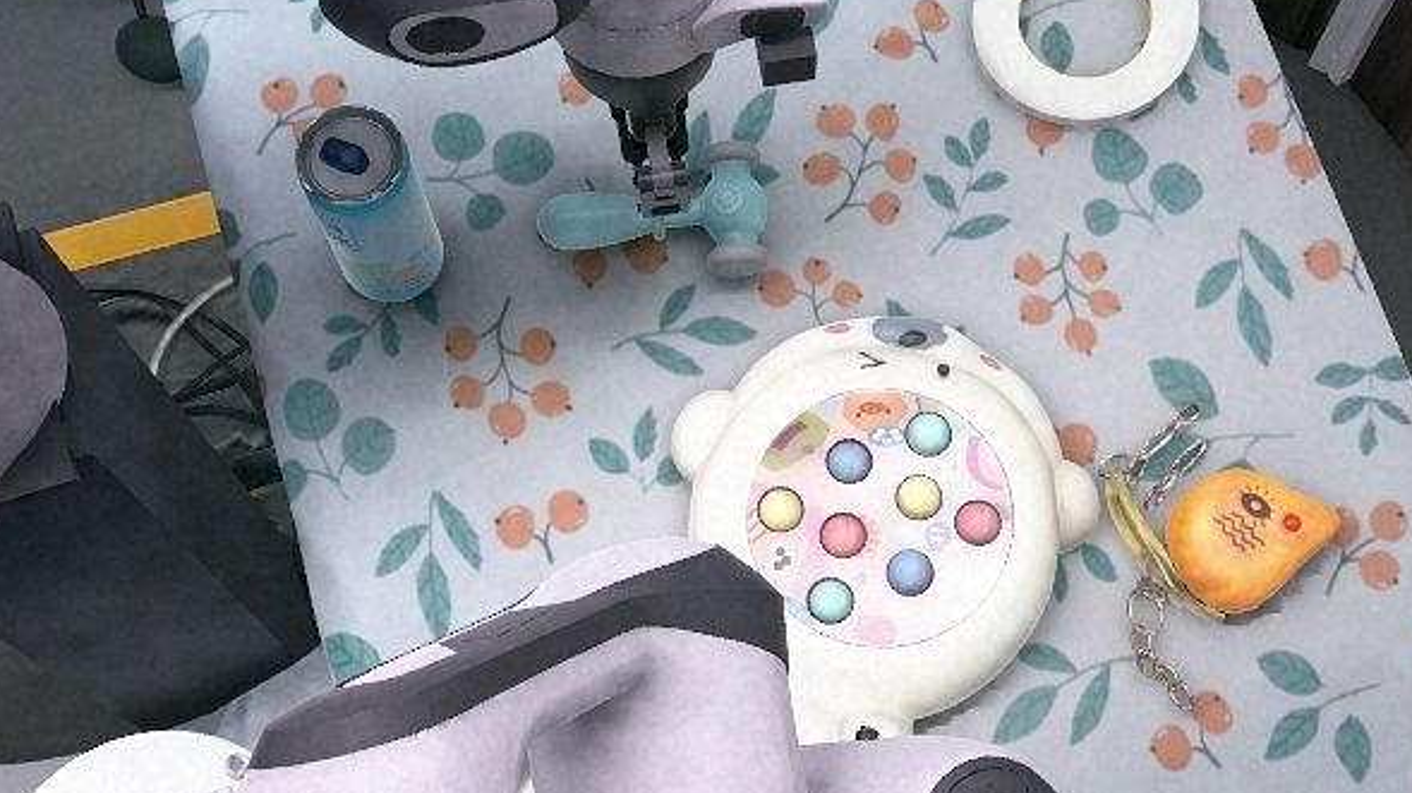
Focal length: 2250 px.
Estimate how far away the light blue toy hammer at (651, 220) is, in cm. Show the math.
Actual size: about 12.6 cm
Opposite edges: (542, 236), (766, 204)
Apparent size = sqrt((766 - 542)^2 + (236 - 204)^2) = 226 px
Distance = focal length * actual size / apparent size = 2250 * 12.6 / 226 = 125.4 cm
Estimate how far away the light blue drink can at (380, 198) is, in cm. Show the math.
Actual size: about 5.4 cm
Opposite edges: (321, 226), (419, 181)
Apparent size = sqrt((419 - 321)^2 + (226 - 181)^2) = 108 px
Distance = focal length * actual size / apparent size = 2250 * 5.4 / 108 = 112.5 cm
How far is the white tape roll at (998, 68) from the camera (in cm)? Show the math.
Actual size: about 13.2 cm
Opposite edges: (971, 21), (1198, 21)
Apparent size = 1198 - 971 = 227 px
Distance = focal length * actual size / apparent size = 2250 * 13.2 / 227 = 130.8 cm
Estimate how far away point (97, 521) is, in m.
1.321
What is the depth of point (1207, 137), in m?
1.297
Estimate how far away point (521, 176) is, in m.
1.278
